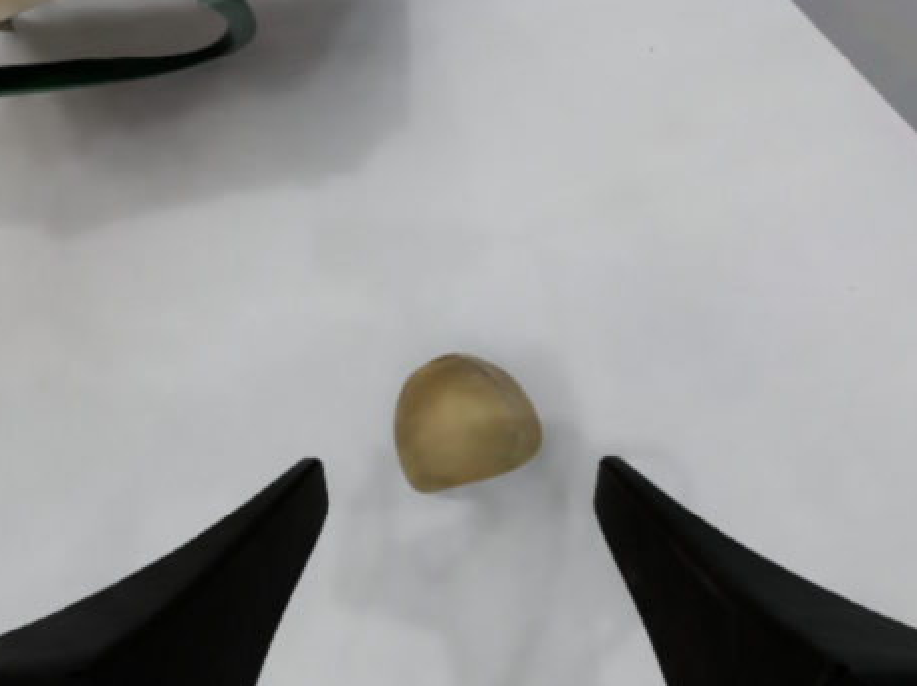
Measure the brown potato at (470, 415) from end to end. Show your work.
Physical size ≈ 5.4 cm
Endpoints: (393, 435), (529, 401)
Size in the image = √((529 − 393)² + (435 − 401)²) = 140 px
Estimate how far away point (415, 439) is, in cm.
12.2
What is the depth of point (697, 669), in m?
0.067
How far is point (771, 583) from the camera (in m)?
0.061
